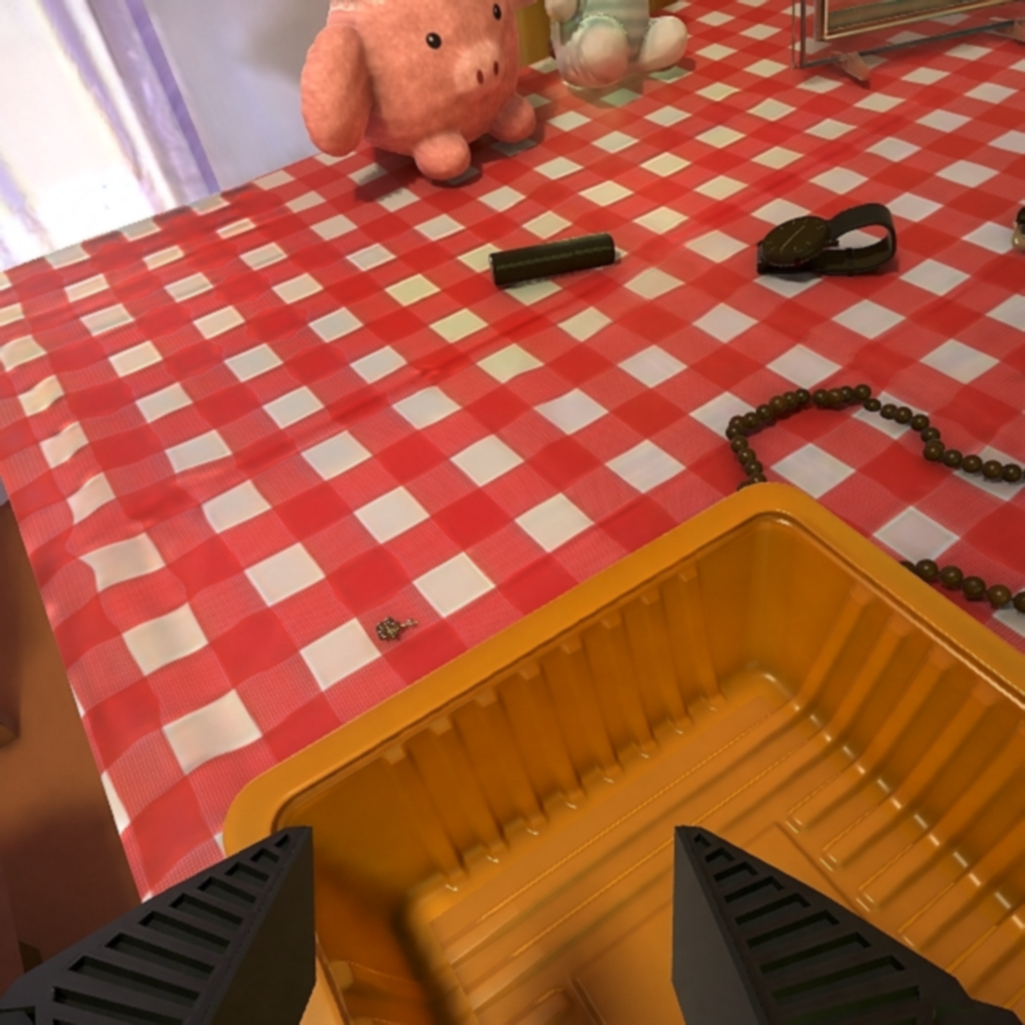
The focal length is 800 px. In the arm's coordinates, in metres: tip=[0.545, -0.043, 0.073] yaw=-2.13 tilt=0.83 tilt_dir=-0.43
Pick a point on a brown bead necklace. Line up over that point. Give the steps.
Brown bead necklace: pixel (969, 465)
Spot straight below the gripper: (559, 1017)
Offset right in the image ≈ 0.180 m
Offset up in the image ≈ 0.193 m
Image right, in the arm's axes = (cos(yaw), sin(yaw)) = (cos(-2.13), sin(-2.13)) = (-0.531, -0.848)
Image up, in the arm's axes = (-sin(yaw), cos(yaw)) = (0.848, -0.531)
Move = offset right × image right + offset up × image up = 0.180 × (-0.531, -0.848) + 0.193 × (0.848, -0.531) = (0.068, -0.255) m
Goal = tip + move = (0.545, -0.043) + (0.068, -0.255) = (0.613, -0.298) m
Length of the move = √(0.068² + (-0.255)²) = 0.264 m
Lined up to begin with (within 0.02 m)? 0.264 ≥ 0.02, so no
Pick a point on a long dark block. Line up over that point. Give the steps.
Long dark block: pixel (591, 247)
Spot straight below the gripper: (559, 1017)
Offset right in the image ≈ 0.037 m
Offset up in the image ≈ 0.385 m
Image right, in the arm's axes = (cos(yaw), sin(yaw)) = (cos(-2.13), sin(-2.13)) = (-0.531, -0.848)
Image up, in the arm's axes = (-sin(yaw), cos(yaw)) = (0.848, -0.531)
Move = offset right × image right + offset up × image up = 0.037 × (-0.531, -0.848) + 0.385 × (0.848, -0.531) = (0.307, -0.236) m
Goal = tip + move = (0.545, -0.043) + (0.307, -0.236) = (0.852, -0.279) m
Length of the move = √(0.307² + (-0.236)²) = 0.387 m
Lined up to begin with (within 0.02 m)? 0.387 ≥ 0.02, so no
